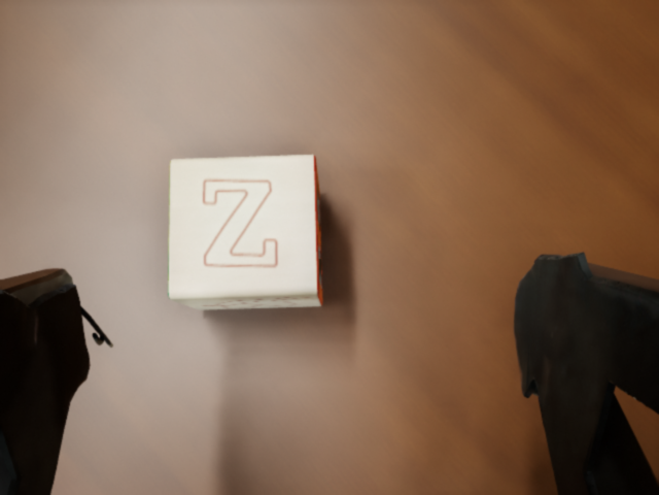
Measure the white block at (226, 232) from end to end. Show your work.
Real size ≈ 3.1 cm
Edge pixels: (168, 234), (321, 230)
Size in the image = sqrt((321 - 168)^2 + (234 - 230)^2) = 153 px
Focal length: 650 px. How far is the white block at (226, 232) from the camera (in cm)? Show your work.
Distance = focal length * real size / size in the image = 650 * 3.1 / 153 = 13.2 cm
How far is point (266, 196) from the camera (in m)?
0.133
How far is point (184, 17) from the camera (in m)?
0.172
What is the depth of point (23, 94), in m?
0.169
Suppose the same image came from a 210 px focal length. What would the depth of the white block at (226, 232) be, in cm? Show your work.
Distance = focal length * real size / size in the image = 210 * 3.1 / 153 = 4.3 cm
